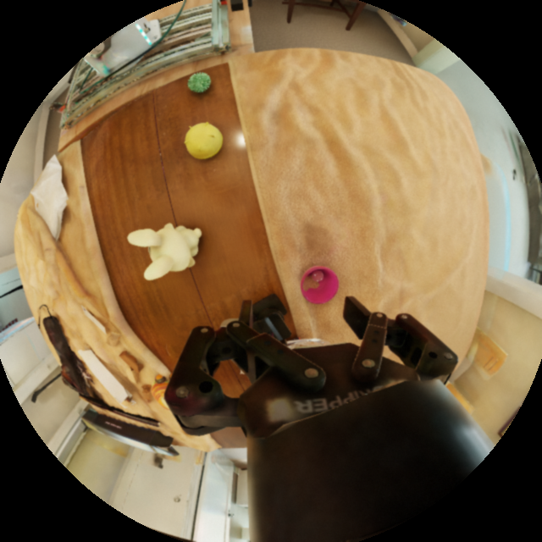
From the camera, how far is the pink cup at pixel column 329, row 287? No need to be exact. Estimated at 12 inches.
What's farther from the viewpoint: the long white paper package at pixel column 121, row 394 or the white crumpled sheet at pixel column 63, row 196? Probably the long white paper package.
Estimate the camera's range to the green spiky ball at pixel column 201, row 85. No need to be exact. Roughly 8 inches.
